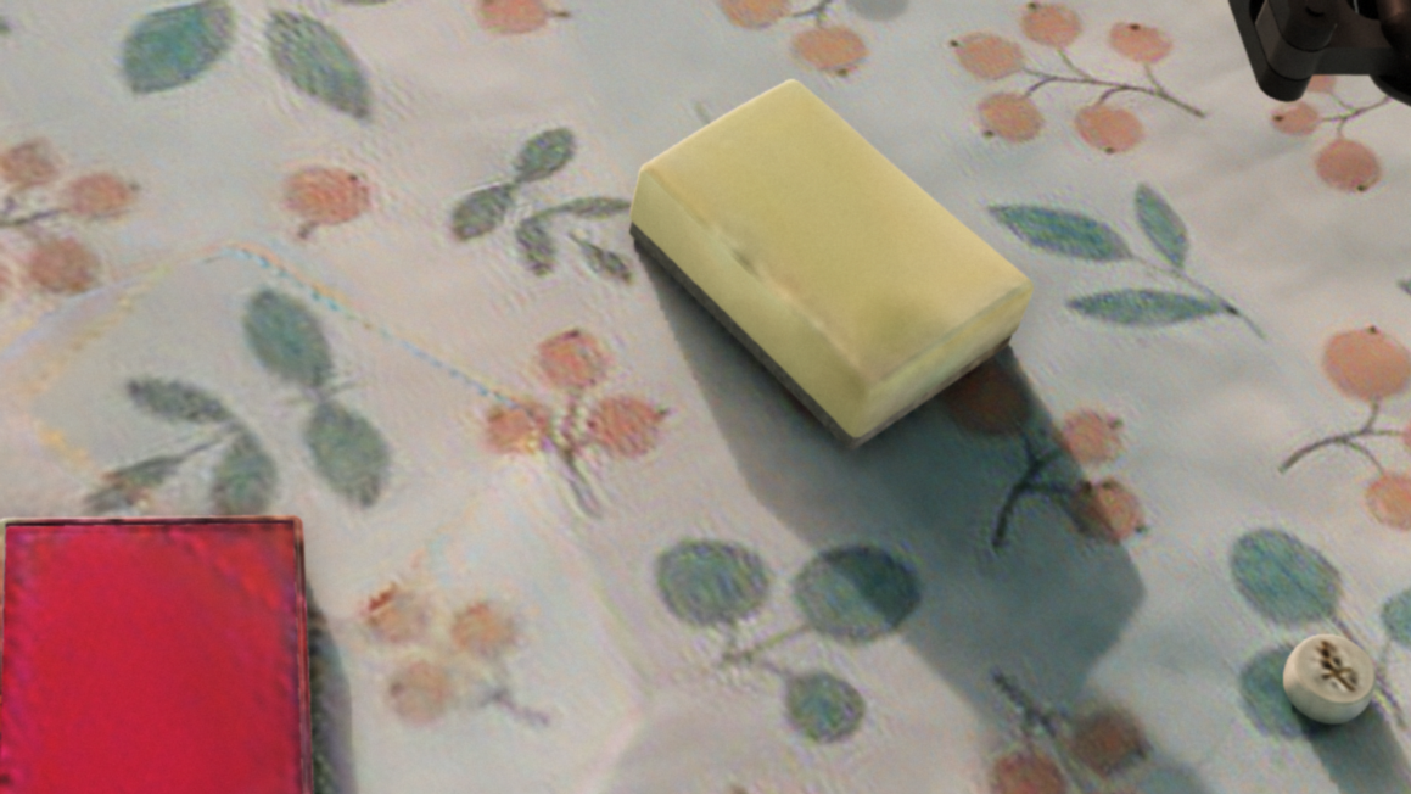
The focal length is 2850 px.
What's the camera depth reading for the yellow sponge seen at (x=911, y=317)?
0.797 metres
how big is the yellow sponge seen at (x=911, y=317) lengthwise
0.103 metres
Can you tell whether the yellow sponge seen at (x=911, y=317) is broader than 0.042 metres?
yep
